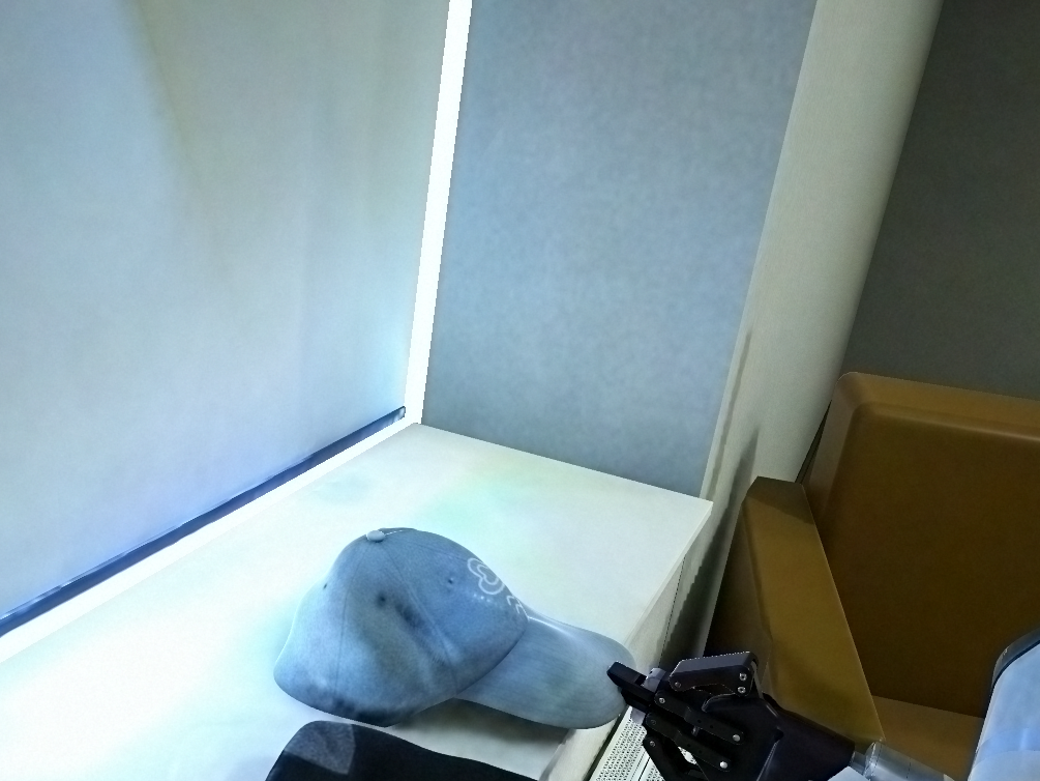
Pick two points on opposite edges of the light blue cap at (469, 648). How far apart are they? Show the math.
Real size: about 25.3 cm
Endpoints: (301, 599), (621, 694)
Apparent size = sqrt((621 - 301)^2 + (694 - 599)^2) = 334 px
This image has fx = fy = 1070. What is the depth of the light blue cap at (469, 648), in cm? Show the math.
Distance from the camera = focal length * real size / apparent size = 1070 * 25.3 / 334 = 81.1 cm
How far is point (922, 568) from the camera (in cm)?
147.7
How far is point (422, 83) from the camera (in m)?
1.16
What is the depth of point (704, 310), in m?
1.22
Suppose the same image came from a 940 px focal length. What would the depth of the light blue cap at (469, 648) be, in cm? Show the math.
Distance from the camera = focal length * real size / apparent size = 940 * 25.3 / 334 = 71.2 cm
